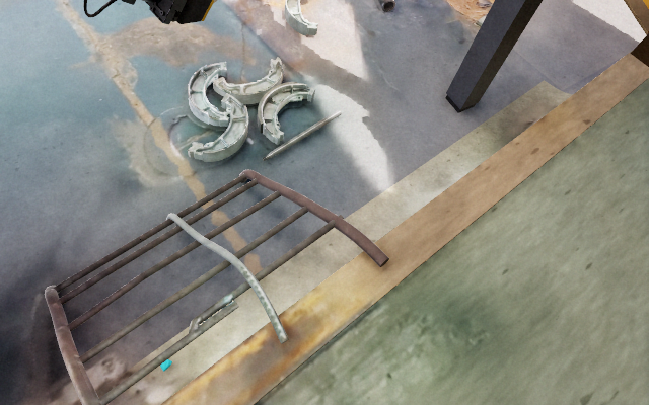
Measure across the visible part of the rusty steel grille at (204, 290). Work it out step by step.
True size ≈ 29.3 cm
Endpoints: (68, 370), (336, 214)
Size in pixels = √((336 - 68)² + (370 - 214)²) = 310 px
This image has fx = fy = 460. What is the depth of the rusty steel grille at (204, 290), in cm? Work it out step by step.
Depth = focal length · true size / size in pixels = 460 · 29.3 / 310 = 43.5 cm
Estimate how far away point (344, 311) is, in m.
0.449
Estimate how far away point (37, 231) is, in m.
0.608
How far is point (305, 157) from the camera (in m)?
0.723
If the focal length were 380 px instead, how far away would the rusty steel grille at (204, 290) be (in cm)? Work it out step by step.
Depth = focal length · true size / size in pixels = 380 · 29.3 / 310 = 35.9 cm
